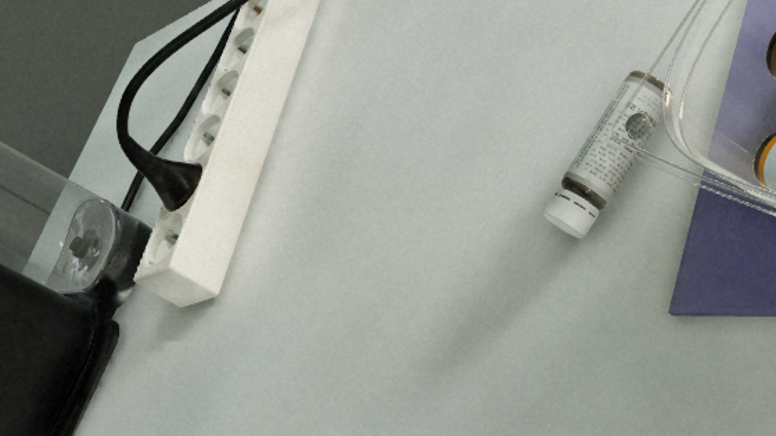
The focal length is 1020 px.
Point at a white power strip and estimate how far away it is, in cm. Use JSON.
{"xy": [198, 249], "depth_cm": 66.8}
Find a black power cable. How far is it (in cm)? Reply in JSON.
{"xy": [121, 130], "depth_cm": 66.3}
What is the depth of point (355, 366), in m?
0.532
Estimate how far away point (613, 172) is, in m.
0.453
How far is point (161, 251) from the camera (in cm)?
69.6
